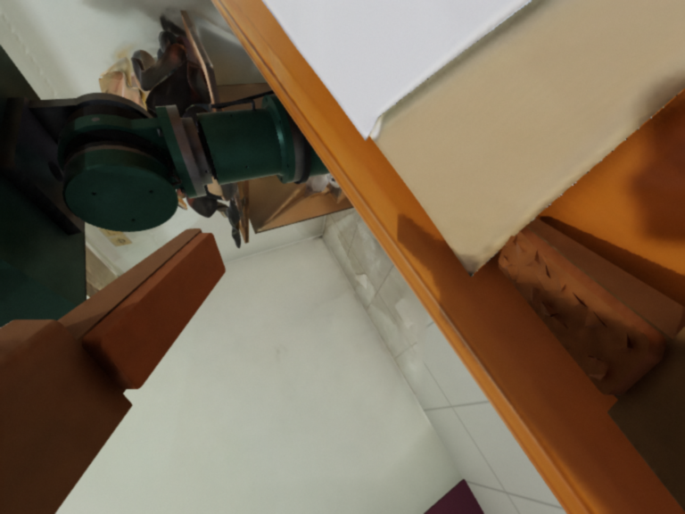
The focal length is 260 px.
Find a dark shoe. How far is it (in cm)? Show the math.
Pixel: (209, 204)
Edge pixels: (189, 205), (217, 208)
Span in pixels = √((217 − 189)² + (208 − 205)²) = 28 px
True span ≈ 11.8 cm
Depth = focal length × true span ÷ span in pixels = 260 × 11.8 ÷ 28 = 109.6 cm
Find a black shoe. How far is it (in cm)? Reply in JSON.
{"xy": [187, 74], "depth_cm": 80.0}
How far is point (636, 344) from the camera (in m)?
0.034
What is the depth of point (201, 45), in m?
0.758
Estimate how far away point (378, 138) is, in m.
0.097
